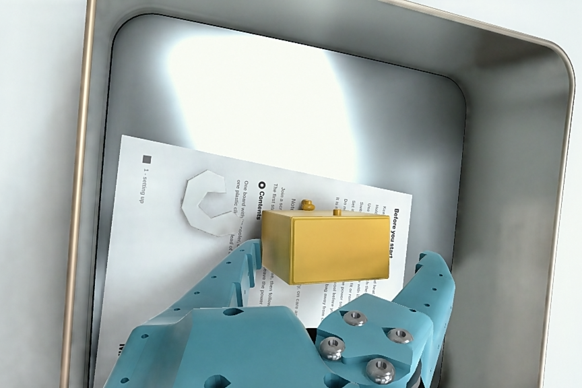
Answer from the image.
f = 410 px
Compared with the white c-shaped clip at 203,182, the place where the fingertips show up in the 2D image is lower.
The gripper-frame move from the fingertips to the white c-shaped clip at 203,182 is 0.040 m left, 0.023 m up and 0.010 m forward.
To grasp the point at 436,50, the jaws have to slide right.
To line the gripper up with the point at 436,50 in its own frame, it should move 0.058 m right and 0.072 m up.
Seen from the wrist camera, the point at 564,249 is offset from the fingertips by 0.159 m right.
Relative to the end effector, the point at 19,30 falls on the left.
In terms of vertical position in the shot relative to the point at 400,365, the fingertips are further up.
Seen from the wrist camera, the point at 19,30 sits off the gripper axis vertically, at 0.080 m up.
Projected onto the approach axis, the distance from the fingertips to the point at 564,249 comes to 0.067 m.
